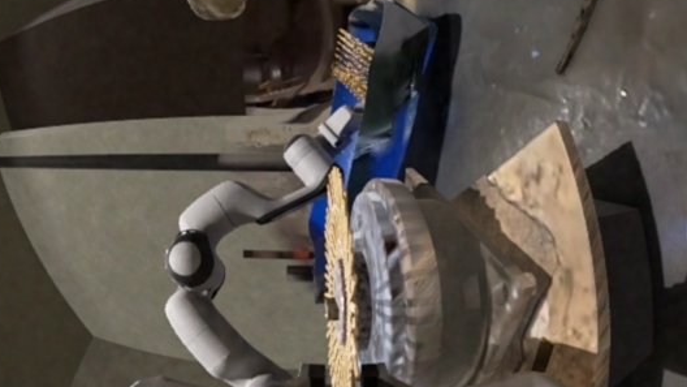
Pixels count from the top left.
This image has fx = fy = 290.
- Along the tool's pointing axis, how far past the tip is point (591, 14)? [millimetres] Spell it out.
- Thirty-three millimetres
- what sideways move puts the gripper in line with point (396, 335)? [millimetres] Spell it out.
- Right: thirty-three millimetres
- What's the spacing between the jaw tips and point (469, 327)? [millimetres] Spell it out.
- Ninety-two millimetres
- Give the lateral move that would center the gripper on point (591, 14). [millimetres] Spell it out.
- Right: two hundred ninety-three millimetres
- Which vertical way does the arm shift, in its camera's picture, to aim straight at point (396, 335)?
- Up
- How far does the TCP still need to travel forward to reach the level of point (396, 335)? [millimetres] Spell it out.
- Seven millimetres
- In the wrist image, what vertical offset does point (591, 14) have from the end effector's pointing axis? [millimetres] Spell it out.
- Up: three hundred five millimetres
